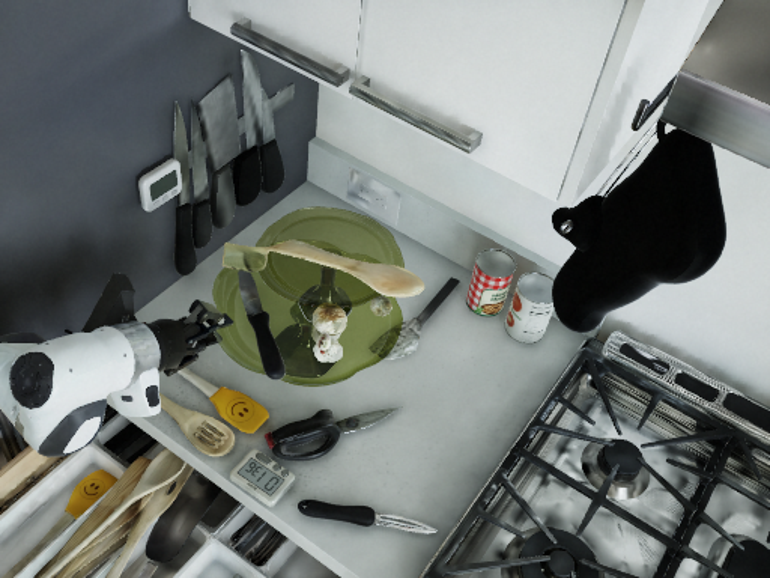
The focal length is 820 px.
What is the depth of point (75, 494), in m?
1.349
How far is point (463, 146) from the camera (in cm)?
97.0
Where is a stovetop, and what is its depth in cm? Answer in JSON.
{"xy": [712, 432], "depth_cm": 133.6}
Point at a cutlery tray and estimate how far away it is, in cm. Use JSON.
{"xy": [56, 485], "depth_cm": 135.0}
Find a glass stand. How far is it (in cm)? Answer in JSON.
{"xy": [328, 228], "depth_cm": 130.1}
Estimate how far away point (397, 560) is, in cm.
117.8
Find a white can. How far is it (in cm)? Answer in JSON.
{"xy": [522, 322], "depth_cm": 144.6}
